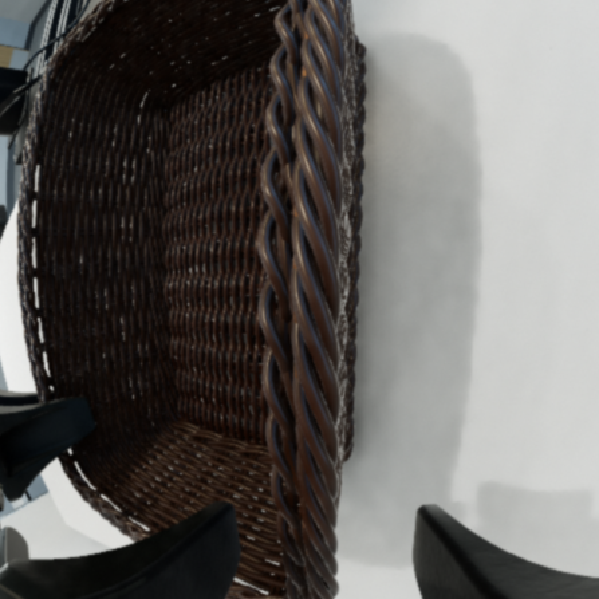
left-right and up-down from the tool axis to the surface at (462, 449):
right by 6.5 cm, up by 0.3 cm
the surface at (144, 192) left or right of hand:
left
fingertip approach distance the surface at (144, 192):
9.3 cm
